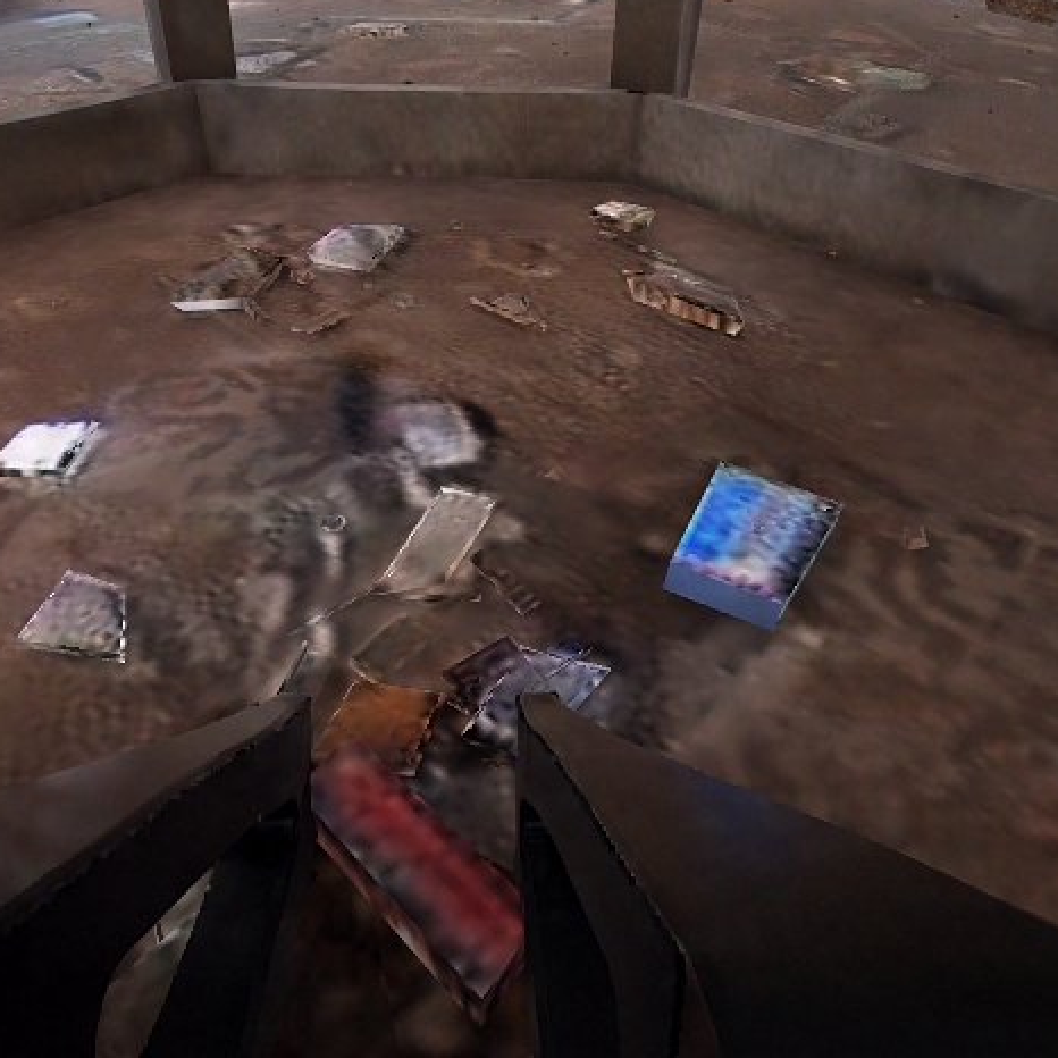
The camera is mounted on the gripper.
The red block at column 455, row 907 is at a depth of 3.7 in.
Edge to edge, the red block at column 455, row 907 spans 0.5 in.
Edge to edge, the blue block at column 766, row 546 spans 0.9 in.
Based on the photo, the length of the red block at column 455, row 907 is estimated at 1.3 in.
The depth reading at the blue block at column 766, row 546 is 6.8 in.
